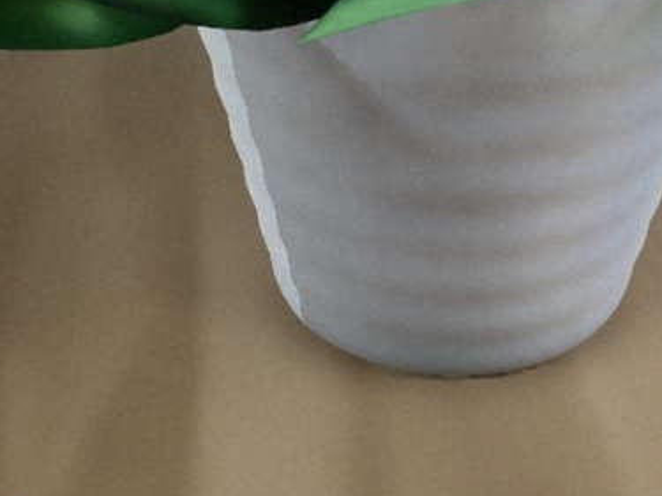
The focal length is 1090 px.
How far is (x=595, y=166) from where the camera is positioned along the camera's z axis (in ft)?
0.576

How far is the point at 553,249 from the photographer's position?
0.616 feet

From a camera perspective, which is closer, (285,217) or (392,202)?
(392,202)

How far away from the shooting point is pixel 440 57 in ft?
0.511

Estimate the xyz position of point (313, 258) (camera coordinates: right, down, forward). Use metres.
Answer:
(-0.003, 0.002, 0.202)

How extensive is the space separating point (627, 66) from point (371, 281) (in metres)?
0.061

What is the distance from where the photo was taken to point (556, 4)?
149 mm

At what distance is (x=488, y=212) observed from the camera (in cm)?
17.8

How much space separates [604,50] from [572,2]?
0.038ft

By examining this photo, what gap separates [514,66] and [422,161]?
0.076ft

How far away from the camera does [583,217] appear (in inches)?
7.25

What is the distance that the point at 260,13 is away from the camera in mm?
112

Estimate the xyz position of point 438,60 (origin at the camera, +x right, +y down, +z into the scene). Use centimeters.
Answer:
(1.5, -2.7, 15.6)

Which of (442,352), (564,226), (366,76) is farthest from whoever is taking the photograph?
(442,352)

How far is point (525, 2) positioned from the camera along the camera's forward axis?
0.148 m

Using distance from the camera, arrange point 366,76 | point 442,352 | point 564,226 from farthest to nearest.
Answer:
1. point 442,352
2. point 564,226
3. point 366,76

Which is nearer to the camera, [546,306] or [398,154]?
[398,154]

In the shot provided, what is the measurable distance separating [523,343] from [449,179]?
0.156 feet

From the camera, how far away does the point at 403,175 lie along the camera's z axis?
0.174 metres

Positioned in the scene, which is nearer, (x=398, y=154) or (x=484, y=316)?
(x=398, y=154)

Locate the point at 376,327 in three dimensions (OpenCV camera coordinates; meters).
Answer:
(0.009, 0.015, 0.206)

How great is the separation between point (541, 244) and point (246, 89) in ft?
0.184
